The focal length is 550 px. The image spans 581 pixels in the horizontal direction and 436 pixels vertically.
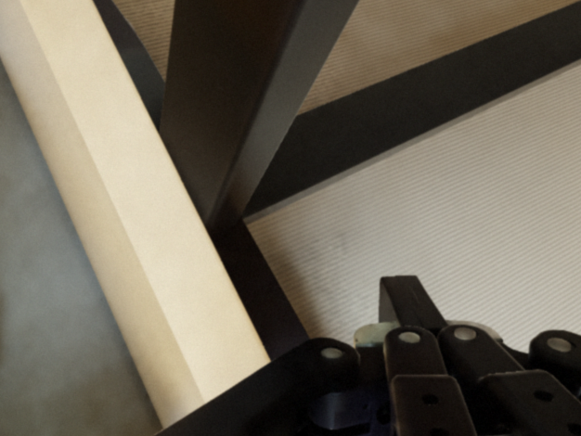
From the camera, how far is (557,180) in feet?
2.940

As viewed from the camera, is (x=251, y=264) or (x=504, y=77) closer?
(x=251, y=264)

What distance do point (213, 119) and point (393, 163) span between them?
0.474 m

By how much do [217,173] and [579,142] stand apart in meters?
0.761

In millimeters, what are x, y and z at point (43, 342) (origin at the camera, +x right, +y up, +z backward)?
(-148, -75, -329)

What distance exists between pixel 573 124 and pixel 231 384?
0.958m

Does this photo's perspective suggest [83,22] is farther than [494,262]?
No

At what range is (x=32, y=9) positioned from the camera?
7.81 inches

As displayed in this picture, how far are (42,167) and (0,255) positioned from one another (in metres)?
0.064

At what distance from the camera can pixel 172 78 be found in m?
0.423

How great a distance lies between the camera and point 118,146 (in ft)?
0.612

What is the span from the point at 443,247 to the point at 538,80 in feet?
0.894

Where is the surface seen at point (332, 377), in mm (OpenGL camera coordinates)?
(8, -32, -110)

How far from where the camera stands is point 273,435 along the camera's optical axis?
10.0cm

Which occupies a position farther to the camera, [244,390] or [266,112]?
[266,112]

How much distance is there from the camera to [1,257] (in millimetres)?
340

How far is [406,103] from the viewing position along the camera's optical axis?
69.1 cm

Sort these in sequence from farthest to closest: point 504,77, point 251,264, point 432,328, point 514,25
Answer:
point 514,25 → point 504,77 → point 251,264 → point 432,328

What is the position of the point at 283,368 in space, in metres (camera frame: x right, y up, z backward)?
(-0.001, -0.030, -0.110)

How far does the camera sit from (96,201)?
0.219 m

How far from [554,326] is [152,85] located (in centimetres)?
63.7

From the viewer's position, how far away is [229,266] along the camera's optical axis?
1.817 feet

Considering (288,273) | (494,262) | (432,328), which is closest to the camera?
(432,328)
